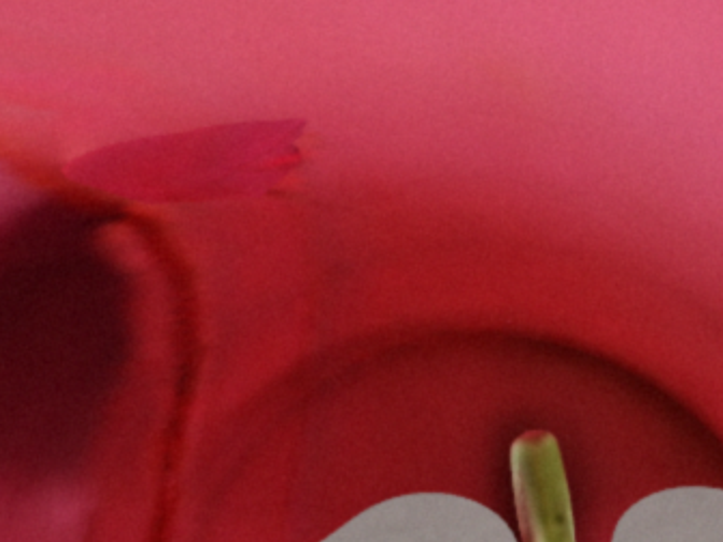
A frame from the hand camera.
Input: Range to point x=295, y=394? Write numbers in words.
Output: sixteen centimetres
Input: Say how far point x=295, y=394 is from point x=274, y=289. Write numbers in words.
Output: two centimetres
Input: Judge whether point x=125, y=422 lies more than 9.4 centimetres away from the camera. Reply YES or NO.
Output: YES
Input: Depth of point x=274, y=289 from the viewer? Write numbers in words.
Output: sixteen centimetres
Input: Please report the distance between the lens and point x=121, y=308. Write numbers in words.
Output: fifteen centimetres
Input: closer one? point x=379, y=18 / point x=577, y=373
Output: point x=379, y=18
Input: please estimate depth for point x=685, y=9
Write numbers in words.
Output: nine centimetres
